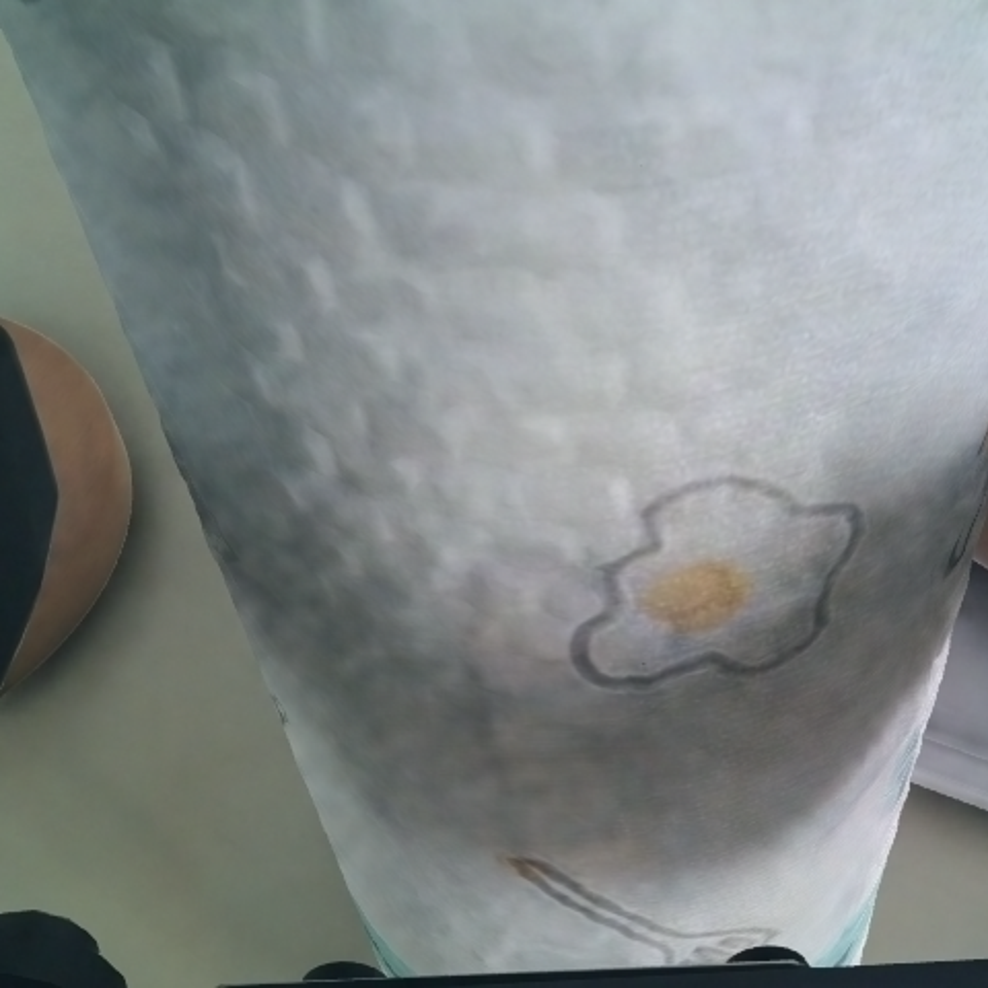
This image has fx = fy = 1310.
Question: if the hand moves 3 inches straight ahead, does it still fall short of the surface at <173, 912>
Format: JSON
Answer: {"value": false}

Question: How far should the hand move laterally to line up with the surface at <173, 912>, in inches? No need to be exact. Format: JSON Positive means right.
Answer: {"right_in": -3}

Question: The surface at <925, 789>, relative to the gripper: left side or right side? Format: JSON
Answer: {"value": "right"}

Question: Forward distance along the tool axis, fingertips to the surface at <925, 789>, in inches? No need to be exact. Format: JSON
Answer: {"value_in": 3}

